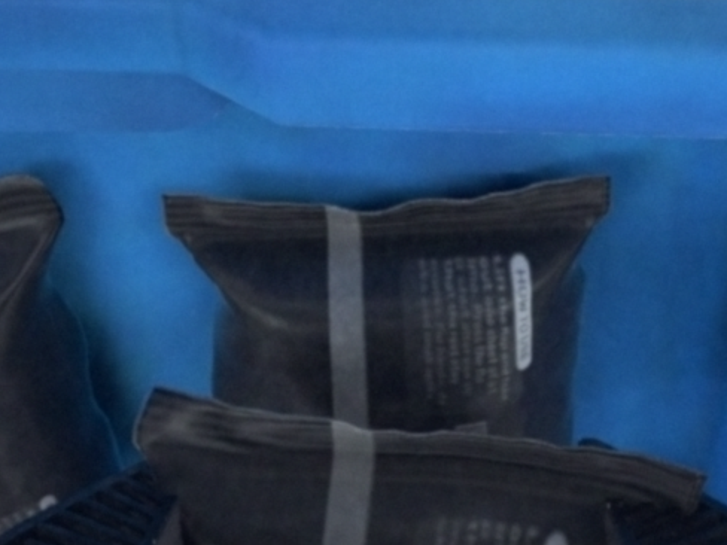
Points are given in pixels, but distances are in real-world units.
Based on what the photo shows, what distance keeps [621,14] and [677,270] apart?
0.12 metres

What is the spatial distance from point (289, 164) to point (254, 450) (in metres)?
0.07

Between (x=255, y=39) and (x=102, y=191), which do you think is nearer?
(x=255, y=39)

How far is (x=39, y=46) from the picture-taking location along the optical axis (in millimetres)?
110

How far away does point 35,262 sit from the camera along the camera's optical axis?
0.20m

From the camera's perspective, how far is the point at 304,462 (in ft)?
0.49

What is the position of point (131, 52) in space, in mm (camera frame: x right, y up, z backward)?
(-26, 25, -109)

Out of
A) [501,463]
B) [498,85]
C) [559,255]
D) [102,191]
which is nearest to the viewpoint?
[498,85]

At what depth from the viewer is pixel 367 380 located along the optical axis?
7.32 inches

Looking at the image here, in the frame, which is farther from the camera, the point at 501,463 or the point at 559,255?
the point at 559,255

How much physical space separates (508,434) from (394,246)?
46 mm

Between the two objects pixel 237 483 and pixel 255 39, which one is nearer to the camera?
pixel 255 39

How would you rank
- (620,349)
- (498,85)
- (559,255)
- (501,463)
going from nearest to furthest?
(498,85)
(501,463)
(559,255)
(620,349)

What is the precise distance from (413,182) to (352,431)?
0.229ft

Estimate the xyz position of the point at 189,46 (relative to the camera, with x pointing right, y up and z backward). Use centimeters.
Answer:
(-1.9, 2.5, -10.7)

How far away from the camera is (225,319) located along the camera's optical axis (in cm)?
19.5

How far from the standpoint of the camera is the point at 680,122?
0.10 metres

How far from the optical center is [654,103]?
98 millimetres

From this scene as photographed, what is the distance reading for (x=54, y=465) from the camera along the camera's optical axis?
8.64 inches

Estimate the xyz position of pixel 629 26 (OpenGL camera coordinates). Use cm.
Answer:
(2.7, 2.5, -9.7)

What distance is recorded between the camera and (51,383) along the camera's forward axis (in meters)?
0.21

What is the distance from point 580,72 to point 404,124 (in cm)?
1.9

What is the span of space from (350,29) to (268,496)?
0.08 metres
